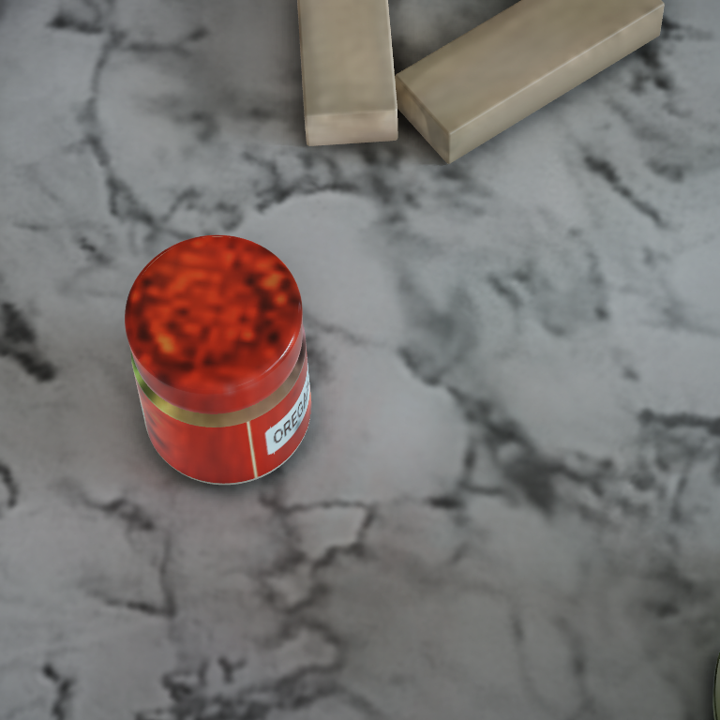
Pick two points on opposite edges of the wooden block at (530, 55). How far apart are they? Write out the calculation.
Real size: about 2.9 cm
Endpoints: (503, 10), (556, 98)
Apparent size = sqrt((556 - 503)^2 + (98 - 10)^2) = 103 px
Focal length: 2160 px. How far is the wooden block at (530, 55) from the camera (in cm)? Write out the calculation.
Depth = focal length * real size / apparent size = 2160 * 2.9 / 103 = 60.8 cm
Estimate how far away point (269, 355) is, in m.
0.513
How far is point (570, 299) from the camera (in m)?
0.581
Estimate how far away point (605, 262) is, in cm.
58.6
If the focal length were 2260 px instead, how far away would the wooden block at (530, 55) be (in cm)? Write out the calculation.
Depth = focal length * real size / apparent size = 2260 * 2.9 / 103 = 63.6 cm
